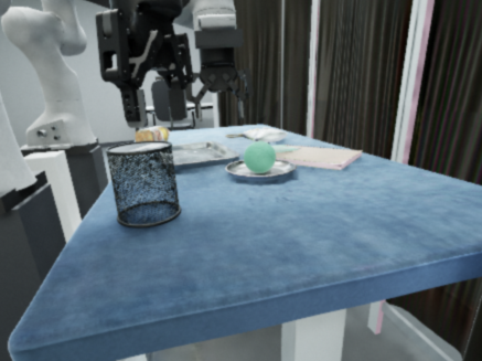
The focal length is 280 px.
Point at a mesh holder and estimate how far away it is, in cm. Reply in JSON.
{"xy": [139, 152], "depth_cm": 33.1}
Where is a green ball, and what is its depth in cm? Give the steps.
Location: (256, 155)
Edges: (243, 157), (275, 157)
Span in the image = 275 − 243 = 32 px
Actual span ≈ 6.0 cm
Depth = focal length × actual span ÷ span in the image = 280 × 6.0 ÷ 32 = 52.5 cm
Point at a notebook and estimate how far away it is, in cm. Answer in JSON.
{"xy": [323, 161], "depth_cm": 57.7}
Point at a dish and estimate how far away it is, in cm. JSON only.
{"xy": [243, 172], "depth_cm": 57.5}
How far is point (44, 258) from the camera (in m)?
0.529
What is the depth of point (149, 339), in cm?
22.0
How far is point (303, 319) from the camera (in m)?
0.395
